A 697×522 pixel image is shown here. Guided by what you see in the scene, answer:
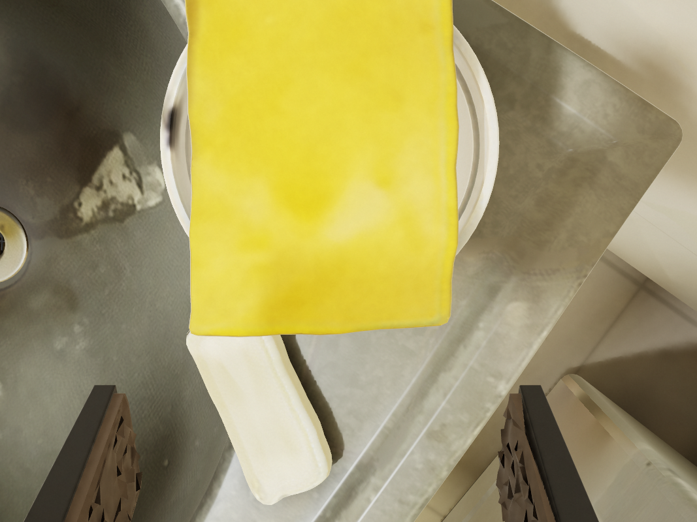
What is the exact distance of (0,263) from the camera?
1.897ft

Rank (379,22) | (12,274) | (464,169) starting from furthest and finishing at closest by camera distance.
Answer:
(12,274), (464,169), (379,22)

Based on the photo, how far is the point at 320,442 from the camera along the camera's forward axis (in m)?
0.347

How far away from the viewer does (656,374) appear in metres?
1.161

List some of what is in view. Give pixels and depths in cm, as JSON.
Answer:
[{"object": "cream soap bar", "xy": [272, 395], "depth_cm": 34.5}]

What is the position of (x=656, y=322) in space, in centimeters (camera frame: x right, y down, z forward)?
(44.6, 8.9, 115.3)

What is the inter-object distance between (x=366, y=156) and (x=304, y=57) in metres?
0.031

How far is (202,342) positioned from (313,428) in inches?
2.40

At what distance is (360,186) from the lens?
211 millimetres

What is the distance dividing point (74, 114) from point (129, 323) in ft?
0.483

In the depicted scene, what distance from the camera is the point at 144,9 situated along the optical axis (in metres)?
0.433

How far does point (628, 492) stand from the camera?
782mm

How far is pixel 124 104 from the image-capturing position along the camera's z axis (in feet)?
1.675

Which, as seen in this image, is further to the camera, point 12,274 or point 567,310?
point 567,310

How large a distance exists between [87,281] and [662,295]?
34.00 inches

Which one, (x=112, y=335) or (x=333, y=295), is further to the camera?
(x=112, y=335)

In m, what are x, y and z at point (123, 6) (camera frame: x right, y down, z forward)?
(-0.126, -0.143, 0.444)

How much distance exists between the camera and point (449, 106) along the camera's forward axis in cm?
20.8
